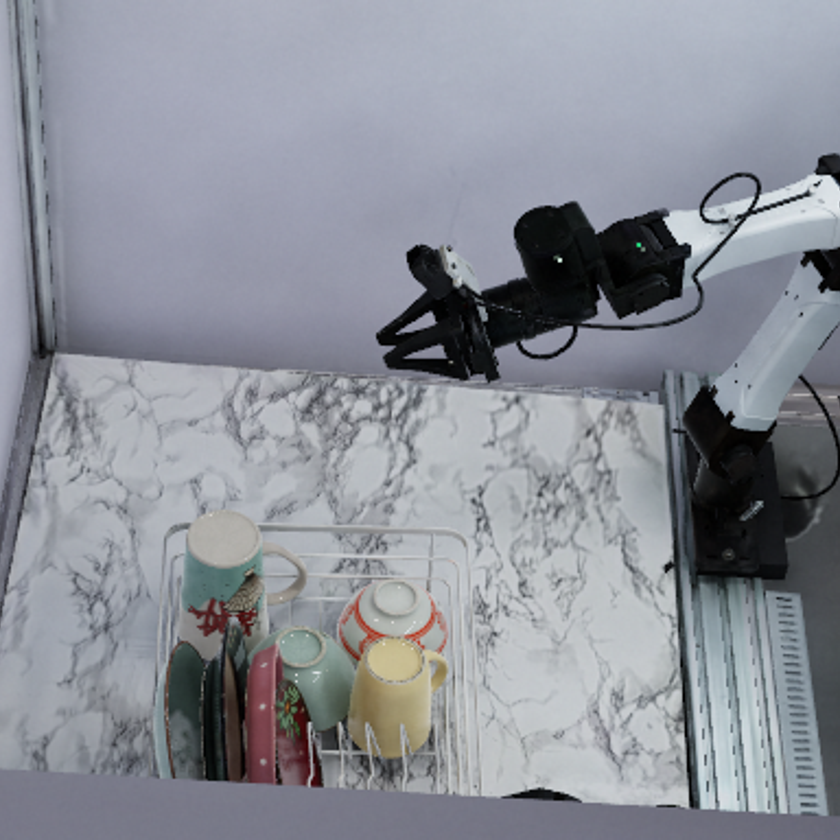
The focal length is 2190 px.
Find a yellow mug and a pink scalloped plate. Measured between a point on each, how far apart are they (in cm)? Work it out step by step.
Yellow mug: pixel (403, 674), depth ~ 208.7 cm
Pink scalloped plate: pixel (257, 736), depth ~ 195.9 cm
Offset in the image plane ~ 13.5 cm
Depth offset = 208.7 - 195.9 = 12.8 cm
Straight-line distance = sqrt(offset in the image plane**2 + depth offset**2) = sqrt(13.5**2 + 12.8**2) = 18.6 cm
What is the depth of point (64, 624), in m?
2.262
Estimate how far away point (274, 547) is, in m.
2.181
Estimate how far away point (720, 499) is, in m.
2.379
